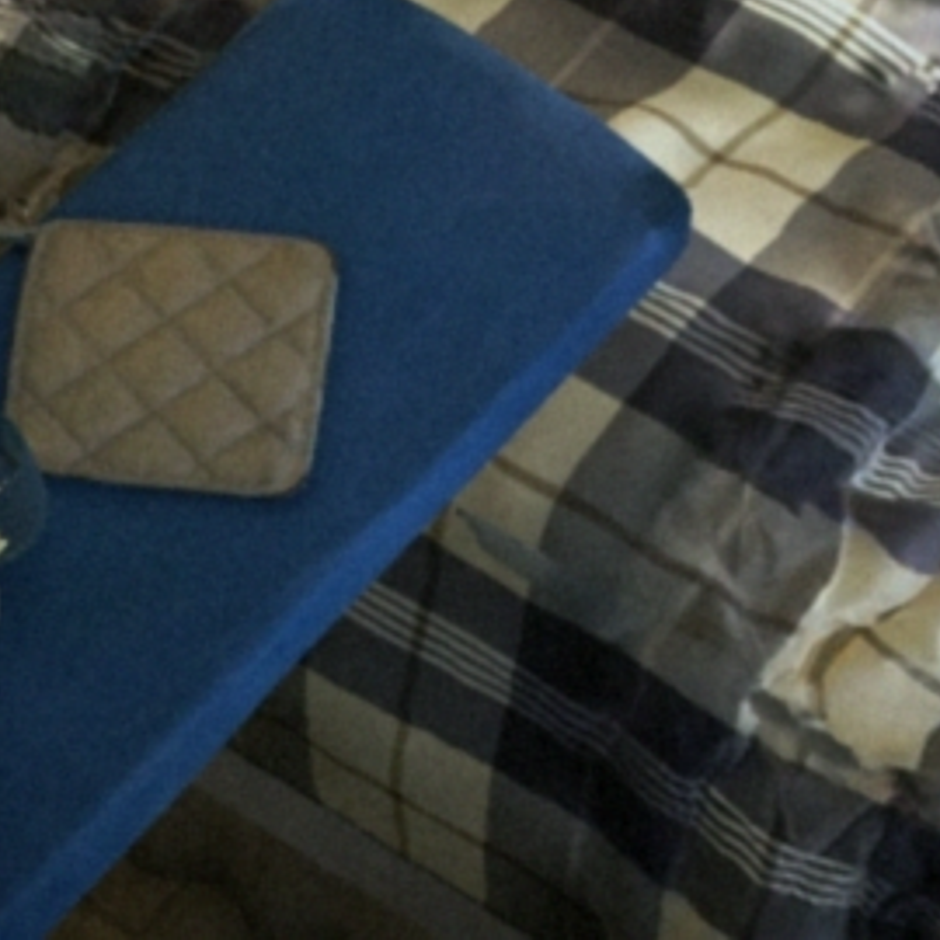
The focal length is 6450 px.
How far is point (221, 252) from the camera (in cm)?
440.8
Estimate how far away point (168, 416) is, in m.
4.33
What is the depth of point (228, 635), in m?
4.24
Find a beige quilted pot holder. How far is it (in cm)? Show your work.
Pixel: (182, 342)
Endpoints: (10, 345), (326, 372)
Size in pixels = √((326 - 10)² + (372 - 345)²) = 317 px
Real size ≈ 21.5 cm
Depth = focal length × real size / size in pixels = 6450 × 21.5 / 317 = 437.5 cm
